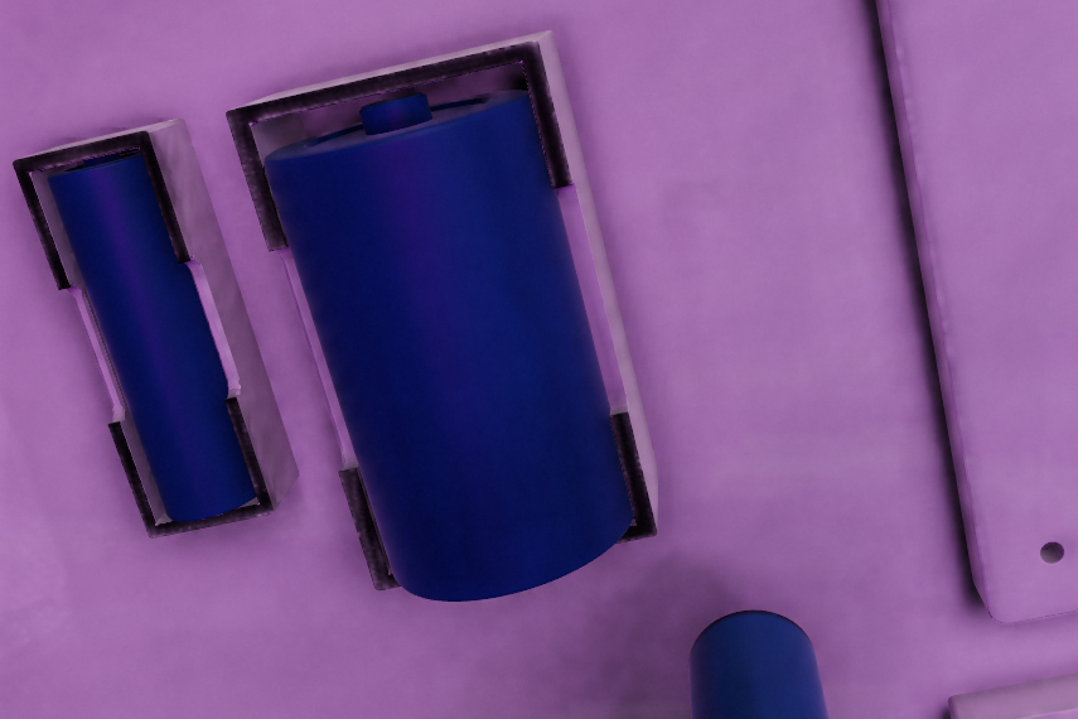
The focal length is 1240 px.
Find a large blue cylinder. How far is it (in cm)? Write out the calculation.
Position in the image: (470, 220)
Edge pixels: (387, 99), (539, 586)
Size in pixels = sqrt((539 - 387)^2 + (586 - 99)^2) = 510 px
Actual size: about 6.2 cm
Depth = focal length * actual size / size in pixels = 1240 * 6.2 / 510 = 15.1 cm
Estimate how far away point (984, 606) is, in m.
0.189
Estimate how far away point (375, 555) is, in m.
0.165
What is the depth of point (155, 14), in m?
0.166
